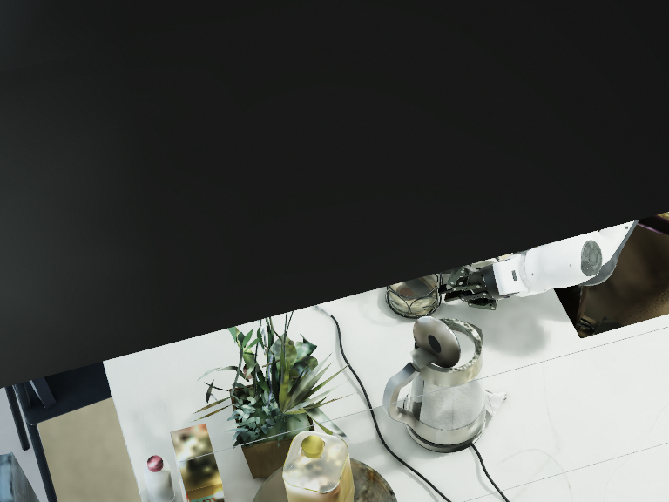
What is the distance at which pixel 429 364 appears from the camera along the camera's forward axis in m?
3.201

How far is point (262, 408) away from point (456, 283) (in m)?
0.516

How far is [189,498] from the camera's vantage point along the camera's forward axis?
10.125ft

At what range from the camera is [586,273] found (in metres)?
3.340

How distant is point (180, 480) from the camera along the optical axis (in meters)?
3.183

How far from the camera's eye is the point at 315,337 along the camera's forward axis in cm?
355.0

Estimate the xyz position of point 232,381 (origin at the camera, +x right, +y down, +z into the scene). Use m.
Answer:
(-0.204, 0.260, 3.485)

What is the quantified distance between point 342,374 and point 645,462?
619 millimetres

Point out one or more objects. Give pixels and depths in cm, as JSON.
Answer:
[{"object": "white bottle", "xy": [156, 470], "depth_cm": 322.1}, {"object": "green potted plant", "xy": [299, 370], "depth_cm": 325.6}]

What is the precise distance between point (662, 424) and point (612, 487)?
0.588ft

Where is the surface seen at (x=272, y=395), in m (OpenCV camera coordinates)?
(-0.116, 0.269, 3.263)

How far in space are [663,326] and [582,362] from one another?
192mm

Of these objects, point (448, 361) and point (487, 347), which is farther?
point (487, 347)

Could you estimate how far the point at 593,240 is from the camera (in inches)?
132.38

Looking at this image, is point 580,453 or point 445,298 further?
point 445,298

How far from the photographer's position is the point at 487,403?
134.01 inches

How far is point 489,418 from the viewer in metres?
3.407
